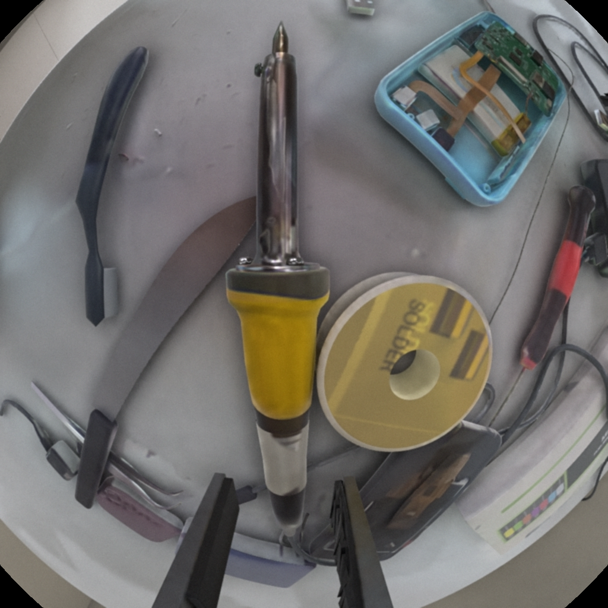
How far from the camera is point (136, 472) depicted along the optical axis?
0.114 m

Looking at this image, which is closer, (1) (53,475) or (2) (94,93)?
(2) (94,93)

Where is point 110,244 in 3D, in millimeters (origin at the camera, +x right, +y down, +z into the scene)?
(-83, -26, 96)

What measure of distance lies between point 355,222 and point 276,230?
1.40 inches

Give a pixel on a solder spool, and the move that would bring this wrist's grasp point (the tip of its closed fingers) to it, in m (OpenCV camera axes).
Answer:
(424, 401), offset (0.048, -0.036, 0.002)

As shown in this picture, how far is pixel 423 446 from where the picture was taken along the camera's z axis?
0.311 feet

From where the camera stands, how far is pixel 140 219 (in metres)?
0.095

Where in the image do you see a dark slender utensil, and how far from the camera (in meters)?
(117, 105), 0.072 meters

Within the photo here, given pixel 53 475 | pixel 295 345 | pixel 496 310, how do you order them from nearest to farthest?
1. pixel 295 345
2. pixel 496 310
3. pixel 53 475

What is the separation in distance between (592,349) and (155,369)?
0.817 feet

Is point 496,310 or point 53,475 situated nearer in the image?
point 496,310

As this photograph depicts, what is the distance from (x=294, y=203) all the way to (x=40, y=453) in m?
0.251

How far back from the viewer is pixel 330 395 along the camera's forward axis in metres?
0.083

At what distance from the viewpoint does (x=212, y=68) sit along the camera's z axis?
8.4cm

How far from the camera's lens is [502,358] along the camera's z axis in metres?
0.105

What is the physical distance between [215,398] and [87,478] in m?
0.115

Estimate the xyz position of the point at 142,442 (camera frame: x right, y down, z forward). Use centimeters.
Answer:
(-8.3, 7.1, 11.2)

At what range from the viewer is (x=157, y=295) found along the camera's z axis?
96mm

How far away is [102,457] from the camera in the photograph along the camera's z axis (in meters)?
0.102
